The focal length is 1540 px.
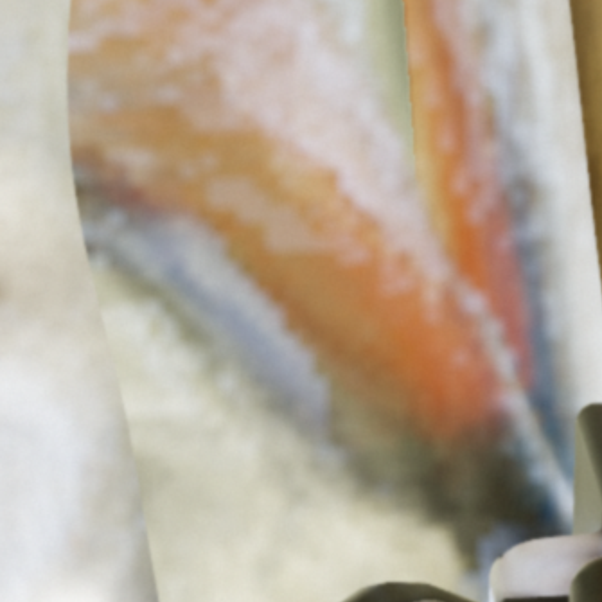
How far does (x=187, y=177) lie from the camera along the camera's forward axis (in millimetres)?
136

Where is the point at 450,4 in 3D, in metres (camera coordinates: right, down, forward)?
(0.015, -0.030, 0.156)

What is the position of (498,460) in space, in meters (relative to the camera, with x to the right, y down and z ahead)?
(0.021, 0.017, 0.164)

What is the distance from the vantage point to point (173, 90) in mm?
133

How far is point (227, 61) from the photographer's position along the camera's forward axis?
13.8cm

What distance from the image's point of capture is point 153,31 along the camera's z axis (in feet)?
0.424

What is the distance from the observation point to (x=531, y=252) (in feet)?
0.548

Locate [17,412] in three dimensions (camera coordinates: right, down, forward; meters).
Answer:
(-0.034, 0.013, 0.187)

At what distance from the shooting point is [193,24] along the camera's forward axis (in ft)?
0.437

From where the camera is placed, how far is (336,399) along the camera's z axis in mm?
152

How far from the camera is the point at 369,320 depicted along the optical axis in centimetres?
15.3

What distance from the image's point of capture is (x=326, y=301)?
0.149 m
